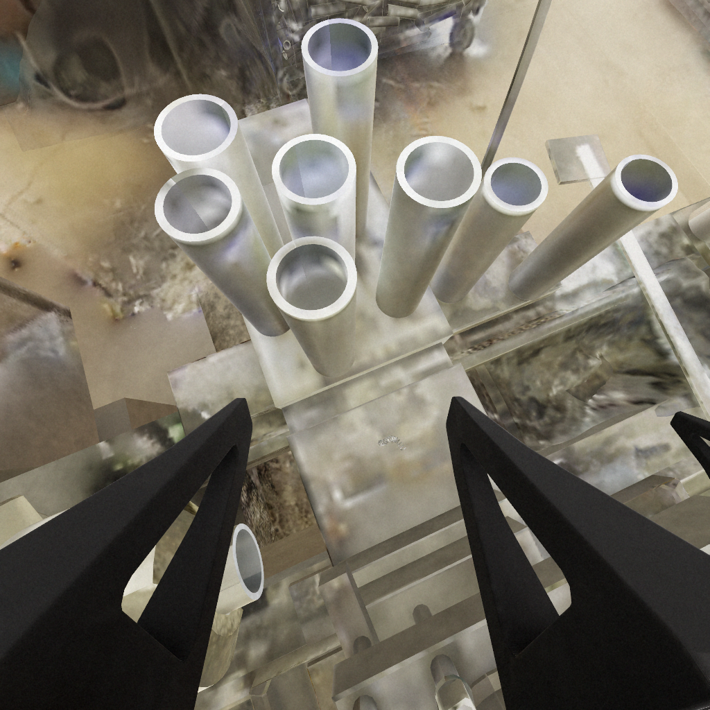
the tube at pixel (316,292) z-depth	21.8 cm
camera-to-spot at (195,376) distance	36.8 cm
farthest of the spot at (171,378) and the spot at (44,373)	The spot at (44,373)
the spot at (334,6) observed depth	133.6 cm
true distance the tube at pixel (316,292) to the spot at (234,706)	40.9 cm
